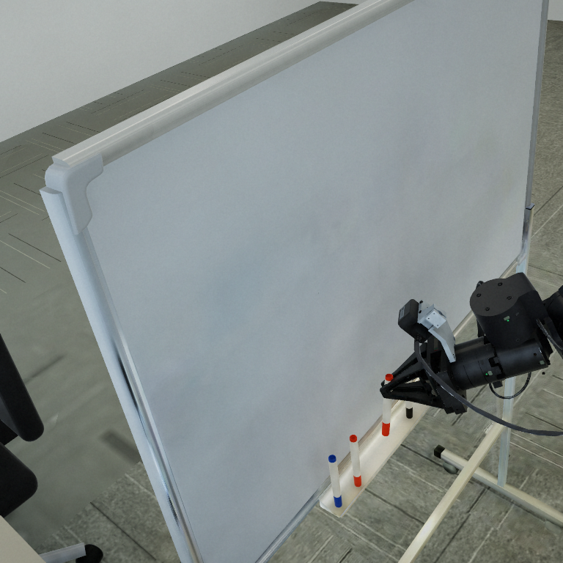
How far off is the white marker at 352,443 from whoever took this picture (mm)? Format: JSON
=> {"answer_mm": 898}
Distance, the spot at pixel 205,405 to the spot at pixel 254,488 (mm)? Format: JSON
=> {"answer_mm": 174}
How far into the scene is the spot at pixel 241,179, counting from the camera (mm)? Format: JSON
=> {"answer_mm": 628}
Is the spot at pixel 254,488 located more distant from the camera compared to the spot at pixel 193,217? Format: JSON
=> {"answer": true}
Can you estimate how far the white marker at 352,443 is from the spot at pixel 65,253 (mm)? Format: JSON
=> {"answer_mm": 519}
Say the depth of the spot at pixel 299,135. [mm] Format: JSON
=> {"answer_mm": 676}
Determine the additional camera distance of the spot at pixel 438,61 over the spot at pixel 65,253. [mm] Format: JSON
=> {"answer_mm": 338}
